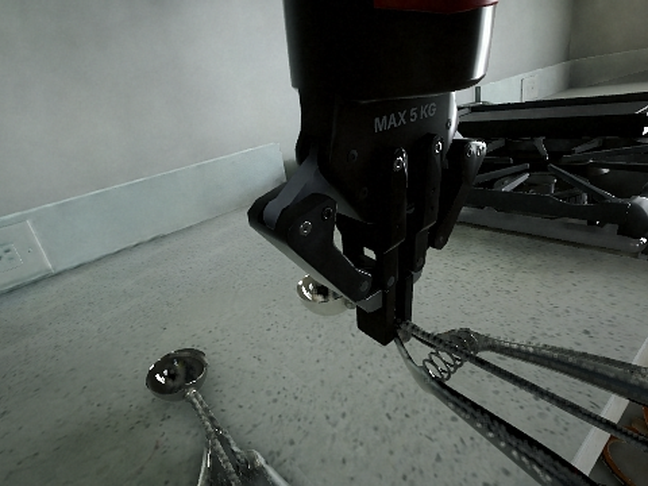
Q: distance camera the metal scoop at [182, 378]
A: 0.275 metres
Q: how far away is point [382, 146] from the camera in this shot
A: 0.143 metres
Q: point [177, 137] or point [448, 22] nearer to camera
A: point [448, 22]
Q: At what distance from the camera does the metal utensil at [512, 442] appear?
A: 0.120 metres
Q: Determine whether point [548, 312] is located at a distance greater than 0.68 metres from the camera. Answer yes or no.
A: no
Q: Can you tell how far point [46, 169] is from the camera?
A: 0.541 metres
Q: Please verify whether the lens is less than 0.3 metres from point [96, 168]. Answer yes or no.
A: no
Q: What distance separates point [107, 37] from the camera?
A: 0.553 metres
